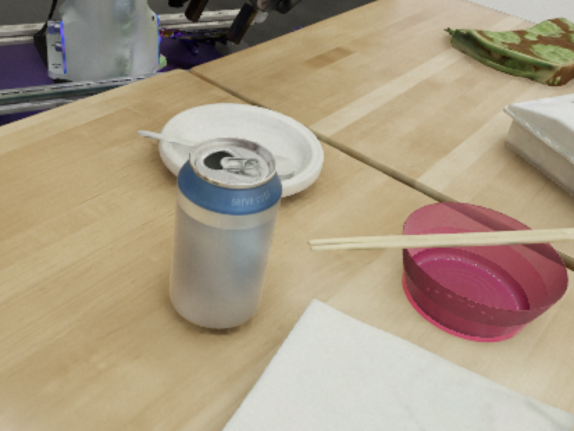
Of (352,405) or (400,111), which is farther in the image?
(400,111)

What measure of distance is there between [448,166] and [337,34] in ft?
1.133

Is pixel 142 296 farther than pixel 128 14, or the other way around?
pixel 128 14

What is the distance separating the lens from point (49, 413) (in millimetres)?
353

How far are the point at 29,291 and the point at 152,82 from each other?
347 millimetres

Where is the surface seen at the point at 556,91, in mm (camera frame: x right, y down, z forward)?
(360, -167, 862)

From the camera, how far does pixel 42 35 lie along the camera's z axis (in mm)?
1035

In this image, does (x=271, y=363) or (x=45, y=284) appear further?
(x=45, y=284)

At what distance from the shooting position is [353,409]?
0.350 metres

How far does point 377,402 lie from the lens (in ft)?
1.173

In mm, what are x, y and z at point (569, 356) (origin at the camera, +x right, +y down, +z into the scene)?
(202, 102, 466)

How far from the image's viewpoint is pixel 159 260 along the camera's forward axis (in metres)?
0.470

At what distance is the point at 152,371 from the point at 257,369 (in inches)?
2.70

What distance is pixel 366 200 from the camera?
1.906 feet

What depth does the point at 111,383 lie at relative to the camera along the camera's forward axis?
377mm

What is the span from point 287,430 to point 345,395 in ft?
0.143

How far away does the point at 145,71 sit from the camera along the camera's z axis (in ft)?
3.000
